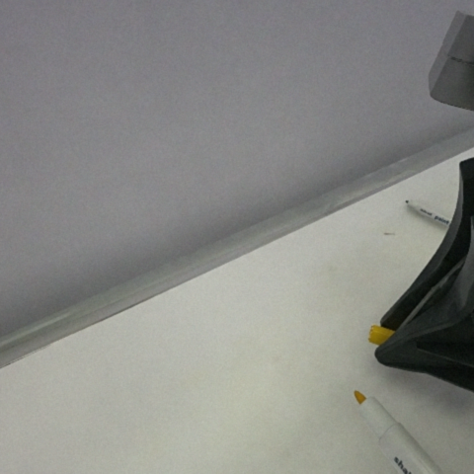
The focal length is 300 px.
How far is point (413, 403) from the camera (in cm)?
20.2
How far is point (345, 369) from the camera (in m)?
0.226
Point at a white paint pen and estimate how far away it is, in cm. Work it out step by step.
Position in the image: (406, 447)
Edge pixels: (380, 449), (404, 428)
Size in pixels = sqrt((404 - 380)^2 + (449 - 428)^2) = 32 px
True size: about 1.1 cm
Distance = focal length * true size / size in pixels = 300 * 1.1 / 32 = 10.3 cm
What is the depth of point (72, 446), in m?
0.211
